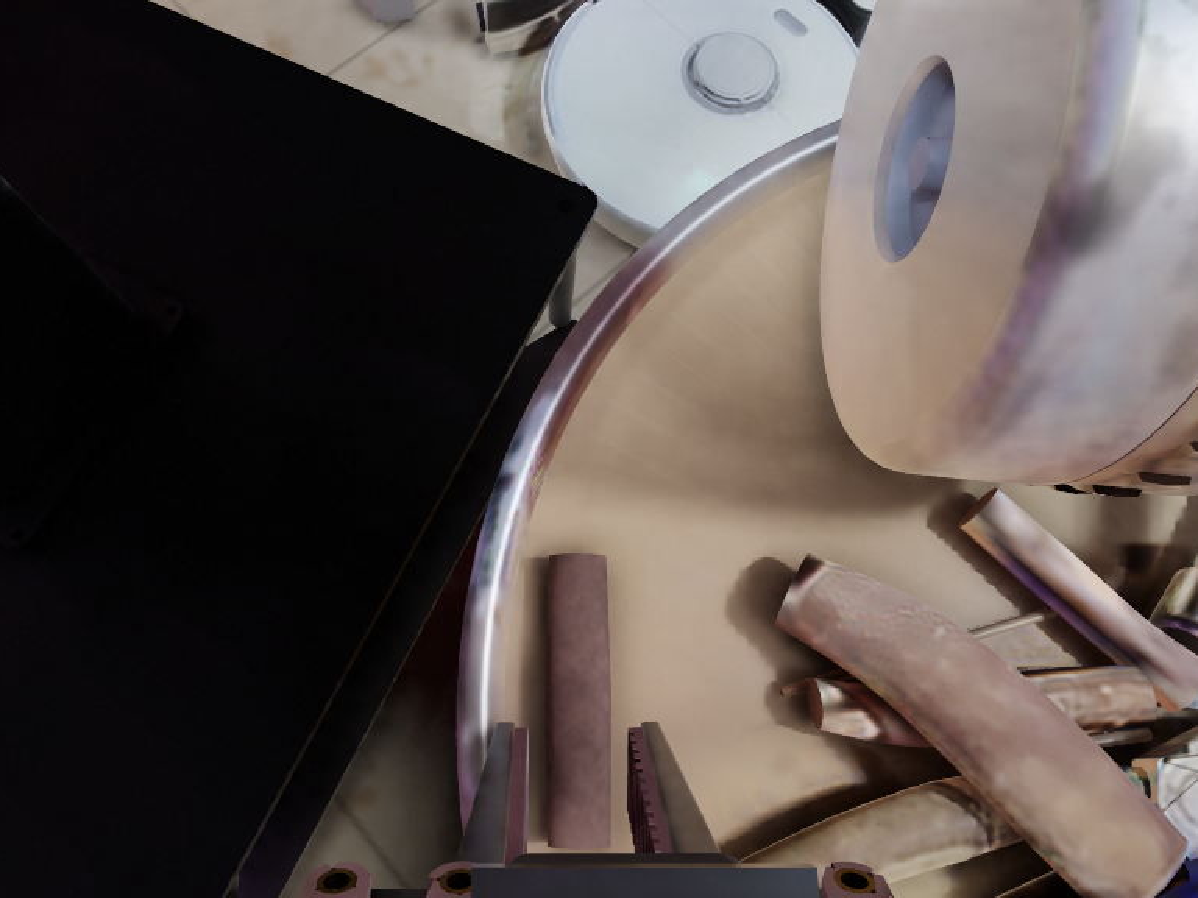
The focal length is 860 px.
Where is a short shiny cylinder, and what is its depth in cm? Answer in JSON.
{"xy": [1017, 530], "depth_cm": 23.7}
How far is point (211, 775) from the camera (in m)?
0.47
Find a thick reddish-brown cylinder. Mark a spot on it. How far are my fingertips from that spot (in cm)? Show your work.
Where the fingertips would meet: pixel (578, 770), depth ≈ 19.3 cm
Thick reddish-brown cylinder: pixel (950, 711), depth ≈ 20.7 cm
Forward = object depth - fingertip depth = 20.7 - 19.3 = 1.4 cm
Right of the fingertips ≈ 9.0 cm
Down from the fingertips ≈ -0.9 cm
Distance = sqrt(forward^2 + right^2 + down^2) = sqrt(1.4^2 + 9.0^2 + (-0.9)^2) = 9.2 cm
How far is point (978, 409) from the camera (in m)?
0.16
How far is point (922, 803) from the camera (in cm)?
21.3
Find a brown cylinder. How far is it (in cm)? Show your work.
Pixel: (585, 781)
Edge pixels: (577, 553), (577, 849)
Size in the image = 849 - 553 = 296 px
Physical size ≈ 7.4 cm
Depth = focal length * physical size / size in the image = 860 * 7.4 / 296 = 21.5 cm
